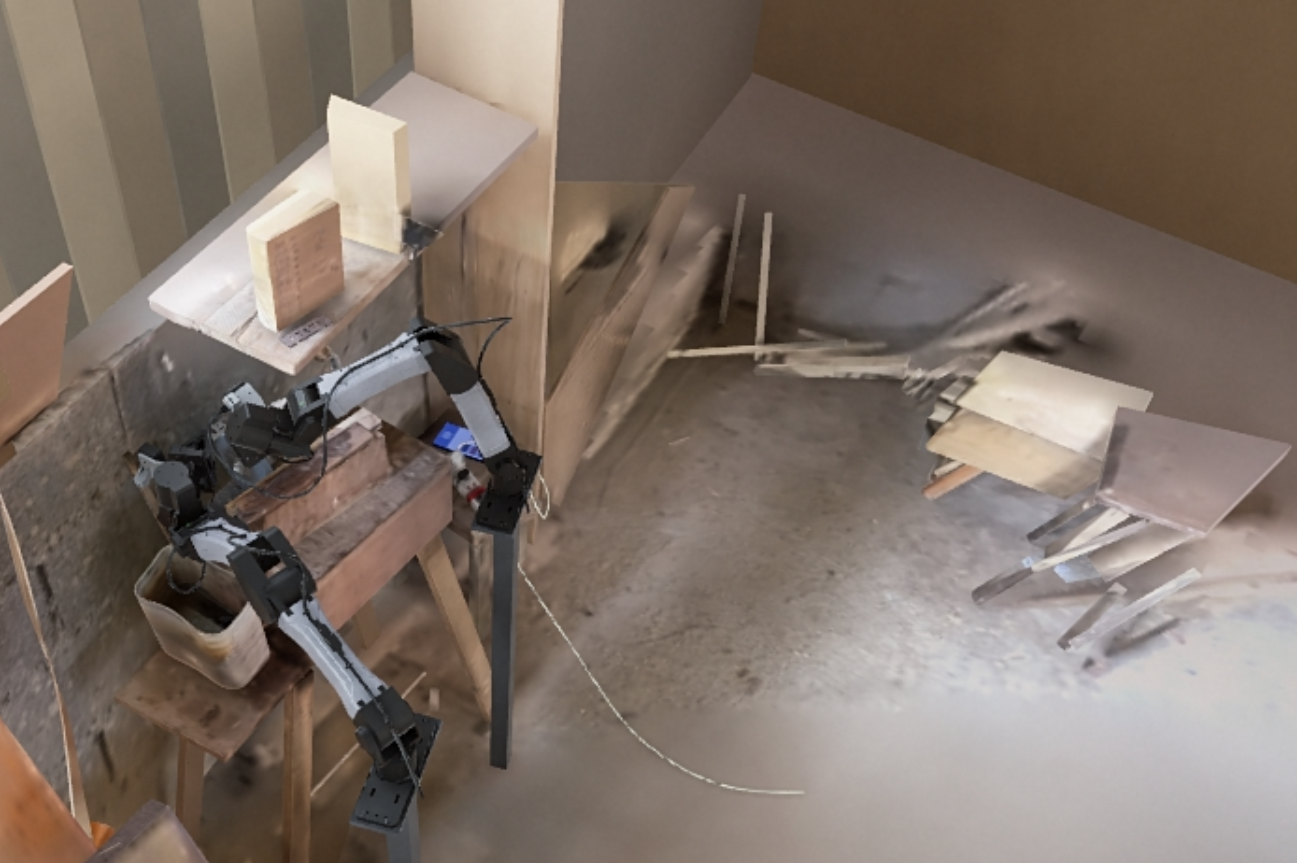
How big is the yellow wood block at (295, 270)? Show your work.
True size ≈ 21.6 cm
Edges: (291, 196), (299, 319)
Apparent size = sqrt((299 - 291)^2 + (319 - 196)^2) = 123 px
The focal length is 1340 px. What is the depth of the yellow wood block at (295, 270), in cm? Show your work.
Distance from the camera = focal length * true size / apparent size = 1340 * 21.6 / 123 = 235.3 cm
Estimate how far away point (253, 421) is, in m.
2.17
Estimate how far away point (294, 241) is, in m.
2.18
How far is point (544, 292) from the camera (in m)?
3.11
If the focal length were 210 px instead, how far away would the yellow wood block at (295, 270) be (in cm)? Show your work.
Distance from the camera = focal length * true size / apparent size = 210 * 21.6 / 123 = 36.9 cm
